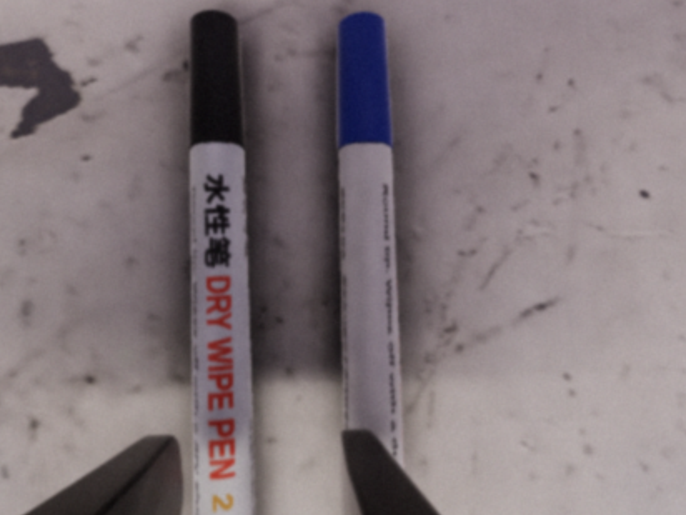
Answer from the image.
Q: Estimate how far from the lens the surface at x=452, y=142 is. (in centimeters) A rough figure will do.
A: 11 cm
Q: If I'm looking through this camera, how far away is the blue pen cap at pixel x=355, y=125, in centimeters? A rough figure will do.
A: 10 cm
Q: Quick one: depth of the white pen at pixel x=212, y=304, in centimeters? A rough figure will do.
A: 9 cm
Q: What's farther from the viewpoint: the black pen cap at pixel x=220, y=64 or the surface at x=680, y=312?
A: The surface at x=680, y=312
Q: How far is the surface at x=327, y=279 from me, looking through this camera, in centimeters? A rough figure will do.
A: 11 cm
